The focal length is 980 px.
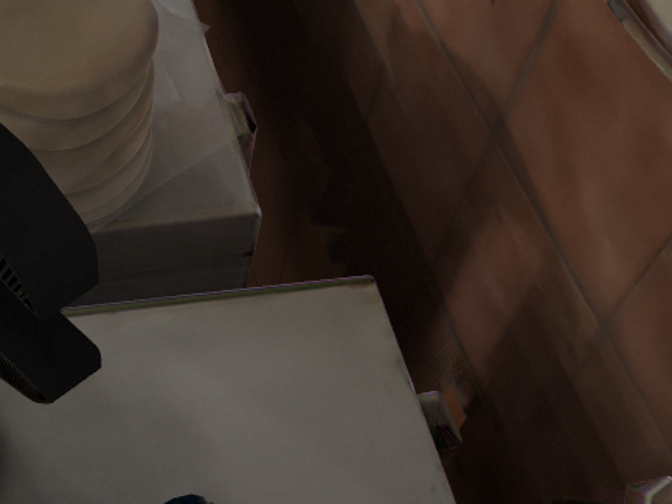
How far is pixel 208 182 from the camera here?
772 mm

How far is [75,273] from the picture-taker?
0.289 metres

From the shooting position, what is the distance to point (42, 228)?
284 millimetres

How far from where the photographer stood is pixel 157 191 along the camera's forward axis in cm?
75.7

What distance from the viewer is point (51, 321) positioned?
34.3 cm

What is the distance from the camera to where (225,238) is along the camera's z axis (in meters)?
0.775

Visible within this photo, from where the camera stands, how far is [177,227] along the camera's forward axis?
747 millimetres

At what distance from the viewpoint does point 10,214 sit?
28.1 centimetres

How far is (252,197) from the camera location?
2.533 feet
